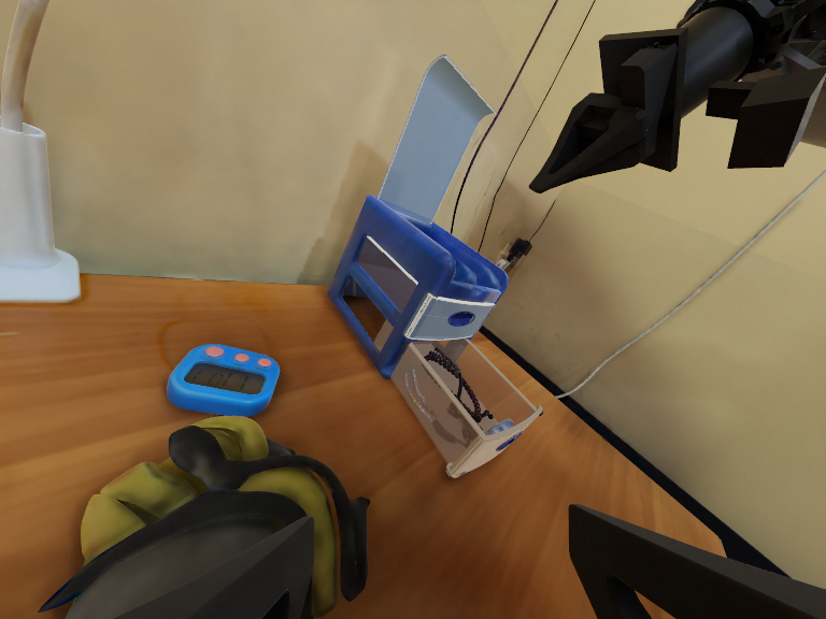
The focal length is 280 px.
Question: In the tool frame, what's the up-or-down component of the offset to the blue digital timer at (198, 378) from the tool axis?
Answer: 1.3 cm up

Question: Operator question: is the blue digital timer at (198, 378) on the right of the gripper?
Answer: no

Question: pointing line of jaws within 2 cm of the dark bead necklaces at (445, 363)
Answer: no

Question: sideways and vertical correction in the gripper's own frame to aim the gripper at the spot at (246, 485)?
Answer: 7.7 cm to the left; 1.2 cm down

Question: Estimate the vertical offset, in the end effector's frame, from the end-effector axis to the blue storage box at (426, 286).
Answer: 8.9 cm up

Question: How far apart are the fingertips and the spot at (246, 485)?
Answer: 8.8 cm

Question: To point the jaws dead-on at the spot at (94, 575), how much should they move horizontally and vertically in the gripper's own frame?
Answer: 12.1 cm to the left; 3.4 cm down

